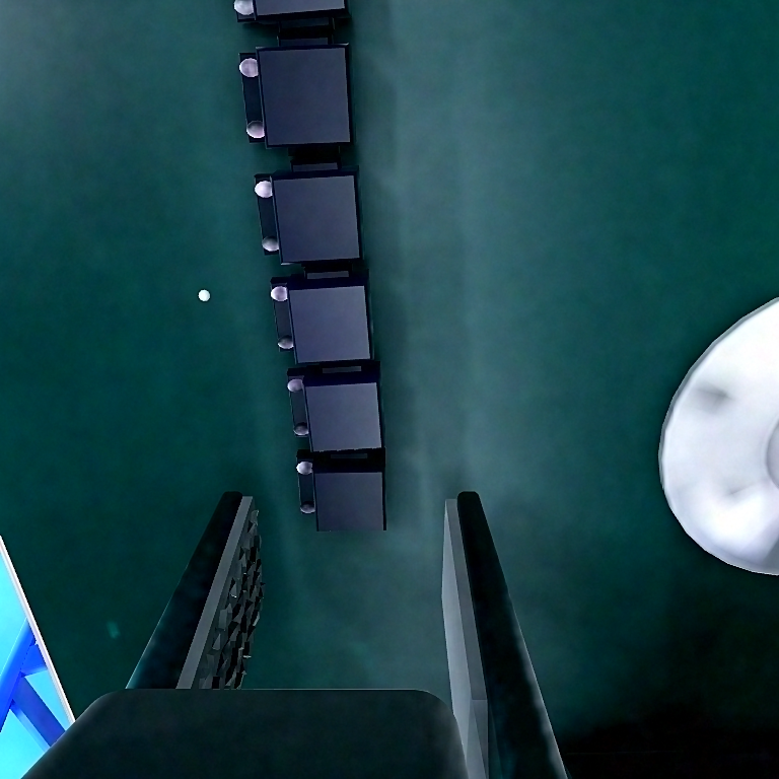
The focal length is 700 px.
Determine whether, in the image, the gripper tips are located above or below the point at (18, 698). above
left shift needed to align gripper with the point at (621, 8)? no
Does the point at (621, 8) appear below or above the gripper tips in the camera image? above
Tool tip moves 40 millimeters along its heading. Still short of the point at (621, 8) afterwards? no
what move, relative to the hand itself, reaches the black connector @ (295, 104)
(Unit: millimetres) 8 millimeters to the left, 82 millimeters up, 6 millimeters forward
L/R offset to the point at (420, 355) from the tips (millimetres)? 14 millimeters to the right
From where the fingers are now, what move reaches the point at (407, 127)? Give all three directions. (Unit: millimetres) 11 millimeters to the right, 78 millimeters up, 17 millimeters forward
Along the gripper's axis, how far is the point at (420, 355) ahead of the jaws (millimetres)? roughly 17 millimeters
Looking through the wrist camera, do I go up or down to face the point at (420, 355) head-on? up
